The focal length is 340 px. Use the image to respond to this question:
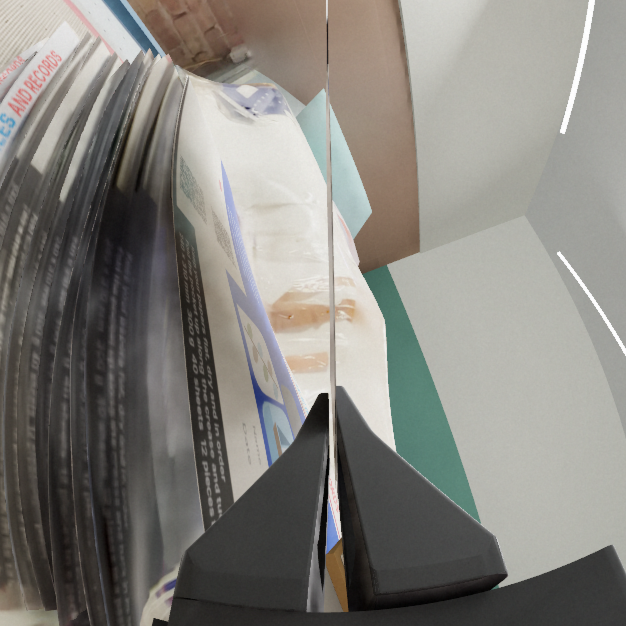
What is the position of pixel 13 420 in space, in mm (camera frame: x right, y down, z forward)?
(-139, 49, 106)

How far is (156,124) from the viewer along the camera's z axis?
0.238 m

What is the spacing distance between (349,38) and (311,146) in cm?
63.7

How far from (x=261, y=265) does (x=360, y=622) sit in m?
0.582

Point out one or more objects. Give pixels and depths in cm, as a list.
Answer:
- flat printed cardboard (233, 437): 16.6 cm

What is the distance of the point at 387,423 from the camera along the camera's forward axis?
19.84 inches

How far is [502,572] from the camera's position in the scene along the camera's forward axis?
30 mm

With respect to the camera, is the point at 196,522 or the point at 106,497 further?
the point at 196,522

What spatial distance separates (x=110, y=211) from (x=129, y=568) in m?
0.179

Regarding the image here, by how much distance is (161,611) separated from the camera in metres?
0.126

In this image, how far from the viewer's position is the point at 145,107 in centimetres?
22.0

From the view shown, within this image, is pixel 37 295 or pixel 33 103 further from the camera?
pixel 33 103

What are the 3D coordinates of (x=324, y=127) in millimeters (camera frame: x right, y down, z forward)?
(43, -836, 1356)

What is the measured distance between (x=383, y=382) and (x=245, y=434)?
432 millimetres

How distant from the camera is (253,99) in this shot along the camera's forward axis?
0.750 m

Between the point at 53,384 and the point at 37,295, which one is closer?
the point at 53,384

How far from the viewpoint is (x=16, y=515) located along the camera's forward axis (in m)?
0.085

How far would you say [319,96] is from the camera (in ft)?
4.222
